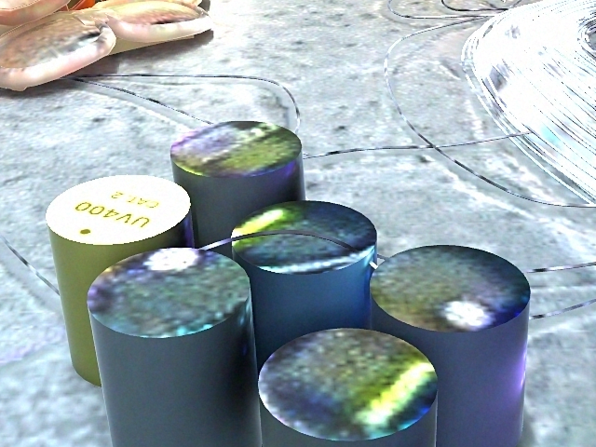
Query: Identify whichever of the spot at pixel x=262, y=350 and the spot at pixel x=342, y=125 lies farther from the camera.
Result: The more distant is the spot at pixel x=342, y=125.
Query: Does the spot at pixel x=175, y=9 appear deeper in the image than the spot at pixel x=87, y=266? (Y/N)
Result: Y.
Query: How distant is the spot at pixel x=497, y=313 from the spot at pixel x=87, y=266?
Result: Straight line: 9.0 centimeters.
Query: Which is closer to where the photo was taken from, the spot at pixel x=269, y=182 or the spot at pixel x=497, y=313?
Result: It looks like the spot at pixel x=497, y=313 is nearer.
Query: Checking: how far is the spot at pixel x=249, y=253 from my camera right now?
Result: The spot at pixel x=249, y=253 sits about 23.2 centimeters away.
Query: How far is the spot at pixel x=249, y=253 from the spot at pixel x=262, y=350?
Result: Around 2.3 centimeters.
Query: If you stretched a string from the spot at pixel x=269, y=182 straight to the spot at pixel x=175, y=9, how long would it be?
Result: Somewhere around 22.2 centimeters.
